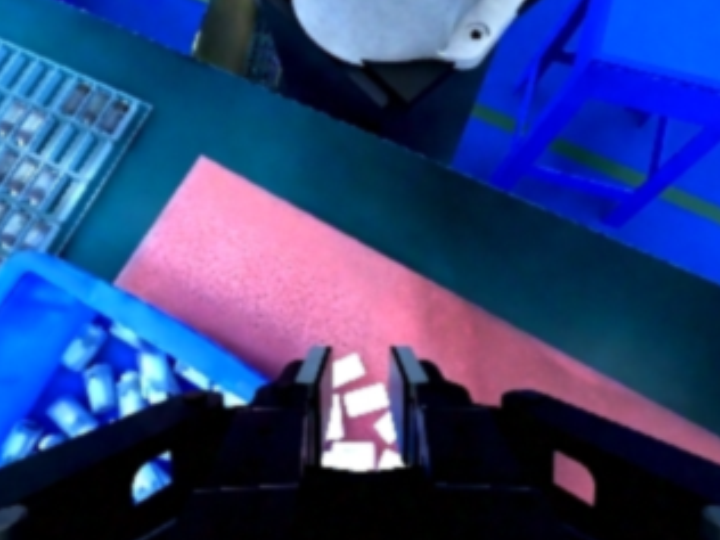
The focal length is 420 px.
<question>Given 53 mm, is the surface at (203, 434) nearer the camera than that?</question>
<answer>No.</answer>
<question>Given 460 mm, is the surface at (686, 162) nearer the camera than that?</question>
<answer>No.</answer>
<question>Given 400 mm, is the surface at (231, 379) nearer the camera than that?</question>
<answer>Yes.</answer>
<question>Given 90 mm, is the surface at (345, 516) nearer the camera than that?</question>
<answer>Yes.</answer>
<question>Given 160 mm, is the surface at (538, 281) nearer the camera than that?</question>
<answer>No.</answer>
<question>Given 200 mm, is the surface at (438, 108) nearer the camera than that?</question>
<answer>No.</answer>
